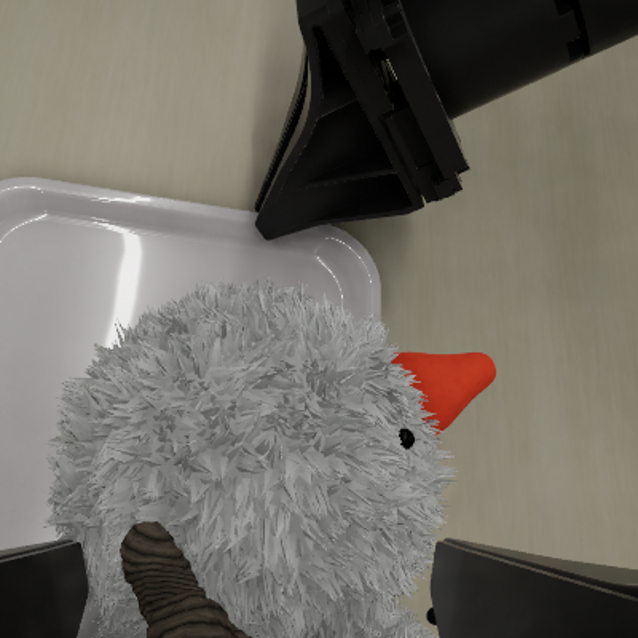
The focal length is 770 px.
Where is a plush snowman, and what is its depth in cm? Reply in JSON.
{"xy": [307, 426], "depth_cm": 17.5}
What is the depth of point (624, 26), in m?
0.279
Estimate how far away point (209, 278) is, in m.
0.366
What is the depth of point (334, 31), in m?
0.274
